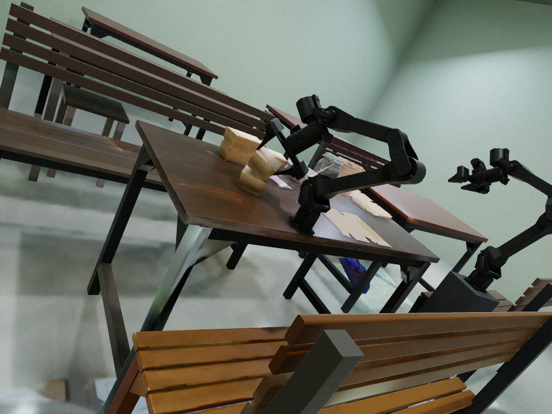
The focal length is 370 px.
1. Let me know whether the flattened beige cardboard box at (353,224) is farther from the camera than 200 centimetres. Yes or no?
no
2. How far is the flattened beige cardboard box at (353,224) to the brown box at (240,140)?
about 50 centimetres
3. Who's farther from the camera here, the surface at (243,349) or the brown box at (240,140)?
the brown box at (240,140)
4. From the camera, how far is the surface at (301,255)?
about 256 centimetres
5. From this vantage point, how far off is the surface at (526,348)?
about 111 centimetres
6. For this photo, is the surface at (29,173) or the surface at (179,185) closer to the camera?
the surface at (179,185)
